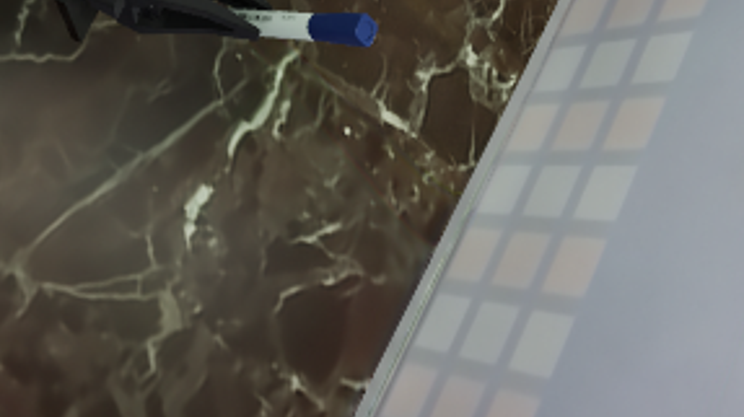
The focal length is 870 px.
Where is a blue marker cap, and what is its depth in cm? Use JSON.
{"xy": [348, 27], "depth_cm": 49.0}
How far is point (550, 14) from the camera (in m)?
0.972
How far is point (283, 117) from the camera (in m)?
0.768
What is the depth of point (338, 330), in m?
0.816
